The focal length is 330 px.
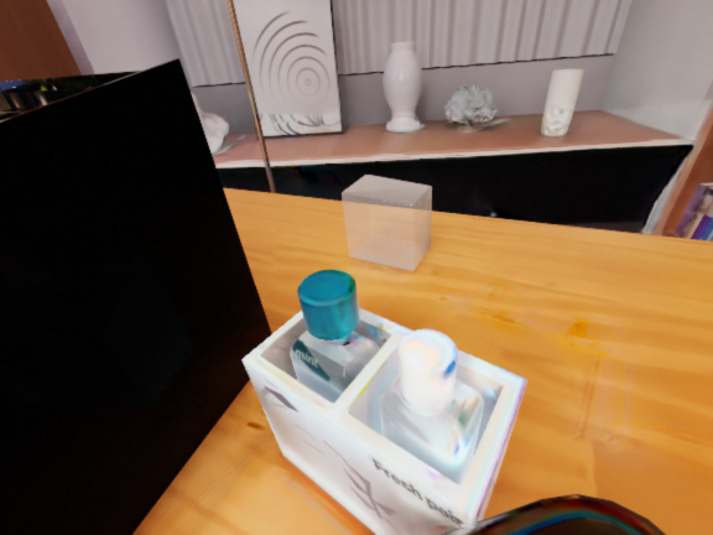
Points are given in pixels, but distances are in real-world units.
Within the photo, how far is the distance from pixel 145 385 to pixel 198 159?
0.134m

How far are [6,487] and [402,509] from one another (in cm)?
16.1

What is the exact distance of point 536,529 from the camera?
4.18 inches

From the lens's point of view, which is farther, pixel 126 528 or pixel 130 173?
pixel 126 528

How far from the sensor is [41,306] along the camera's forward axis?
13.9 centimetres

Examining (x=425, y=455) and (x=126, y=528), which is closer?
(x=425, y=455)

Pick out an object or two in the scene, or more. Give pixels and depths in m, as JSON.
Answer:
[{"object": "translucent plastic box", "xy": [374, 206], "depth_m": 0.363}]

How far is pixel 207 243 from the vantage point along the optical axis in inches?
8.49

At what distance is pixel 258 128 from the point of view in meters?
1.141

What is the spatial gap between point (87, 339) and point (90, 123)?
9.8 cm

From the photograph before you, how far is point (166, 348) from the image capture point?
7.80 inches

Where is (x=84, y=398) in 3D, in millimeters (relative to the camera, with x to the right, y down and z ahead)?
(-129, 62, 160)

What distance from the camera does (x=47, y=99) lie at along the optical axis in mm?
210

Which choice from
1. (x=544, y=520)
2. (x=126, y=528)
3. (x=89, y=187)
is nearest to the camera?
(x=544, y=520)

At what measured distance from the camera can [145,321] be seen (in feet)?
0.601

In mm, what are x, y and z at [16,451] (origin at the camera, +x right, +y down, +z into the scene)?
(-139, 75, 138)

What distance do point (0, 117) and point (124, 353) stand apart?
0.508ft

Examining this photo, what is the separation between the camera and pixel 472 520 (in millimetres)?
105
